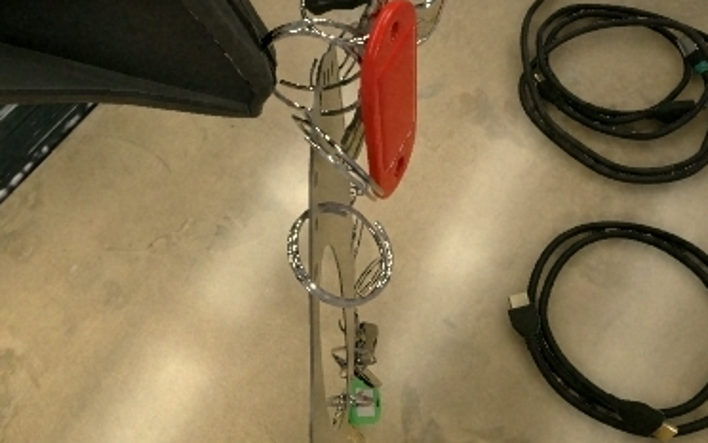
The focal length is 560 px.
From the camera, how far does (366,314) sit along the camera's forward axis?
408 millimetres

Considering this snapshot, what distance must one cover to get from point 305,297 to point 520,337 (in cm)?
15.8

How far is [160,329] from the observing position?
407 millimetres

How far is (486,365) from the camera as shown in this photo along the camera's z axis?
387 millimetres

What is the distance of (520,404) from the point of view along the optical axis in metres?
0.374

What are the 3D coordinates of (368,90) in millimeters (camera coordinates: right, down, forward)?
(3, -24, 102)

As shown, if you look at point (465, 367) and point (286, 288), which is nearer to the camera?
point (465, 367)

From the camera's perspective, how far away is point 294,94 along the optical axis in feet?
1.680

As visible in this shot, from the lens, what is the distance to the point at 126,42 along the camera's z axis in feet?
0.315

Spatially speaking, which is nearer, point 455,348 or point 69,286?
point 455,348

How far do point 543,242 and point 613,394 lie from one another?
118mm

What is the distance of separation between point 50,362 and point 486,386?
0.310m

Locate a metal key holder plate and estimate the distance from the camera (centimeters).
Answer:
[337, 210], 12.3 centimeters

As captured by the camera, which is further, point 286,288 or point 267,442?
point 286,288

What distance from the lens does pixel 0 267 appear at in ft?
1.434

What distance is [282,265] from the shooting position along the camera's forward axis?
0.429 meters

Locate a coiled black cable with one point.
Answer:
(522, 305)

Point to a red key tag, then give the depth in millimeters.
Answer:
(385, 120), 113 millimeters

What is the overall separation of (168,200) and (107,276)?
0.077m

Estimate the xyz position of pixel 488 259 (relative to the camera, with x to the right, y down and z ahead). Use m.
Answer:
(0.102, 0.030, 0.426)
